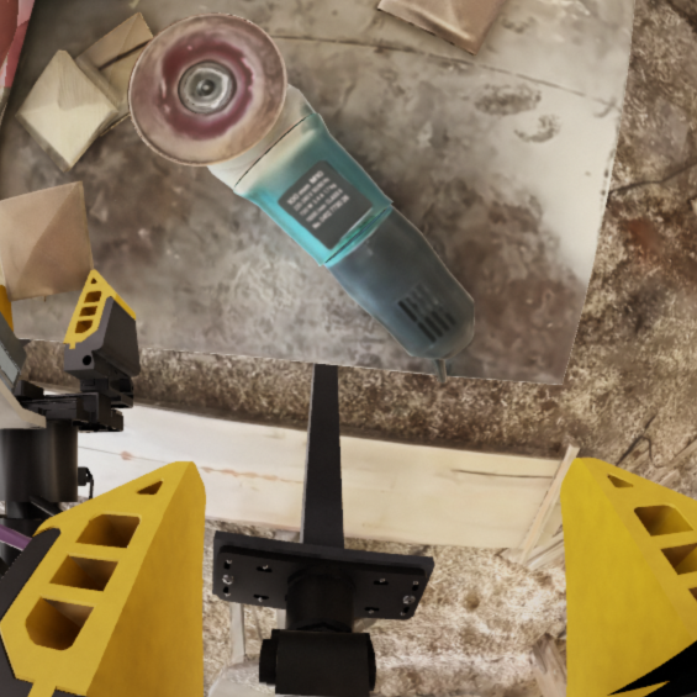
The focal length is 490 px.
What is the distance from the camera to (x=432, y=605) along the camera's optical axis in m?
1.556

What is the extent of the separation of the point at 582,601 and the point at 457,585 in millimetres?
1679

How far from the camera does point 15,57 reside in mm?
274

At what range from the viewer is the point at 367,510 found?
4.307ft

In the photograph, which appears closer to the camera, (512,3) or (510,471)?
(512,3)

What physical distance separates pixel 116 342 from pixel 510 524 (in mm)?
1374

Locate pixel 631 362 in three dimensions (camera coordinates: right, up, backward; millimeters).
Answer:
(796, -26, -1234)

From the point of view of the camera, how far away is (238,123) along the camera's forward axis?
0.230m

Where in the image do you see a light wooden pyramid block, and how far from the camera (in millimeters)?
(63, 107), 283 millimeters

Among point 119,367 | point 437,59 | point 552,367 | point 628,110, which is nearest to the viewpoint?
point 119,367

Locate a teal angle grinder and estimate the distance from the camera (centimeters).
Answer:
[216, 82], 22.4 centimeters

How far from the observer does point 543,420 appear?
130.1cm

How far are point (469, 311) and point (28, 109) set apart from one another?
35.4 cm

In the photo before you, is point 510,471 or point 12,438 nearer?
point 12,438

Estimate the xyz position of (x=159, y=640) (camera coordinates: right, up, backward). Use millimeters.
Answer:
(-34, -51, -72)

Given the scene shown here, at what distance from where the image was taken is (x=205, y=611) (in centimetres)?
155.9

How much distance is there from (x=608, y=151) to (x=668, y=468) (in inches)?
59.74

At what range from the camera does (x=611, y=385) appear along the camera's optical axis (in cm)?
126.7

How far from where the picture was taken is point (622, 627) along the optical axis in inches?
2.78
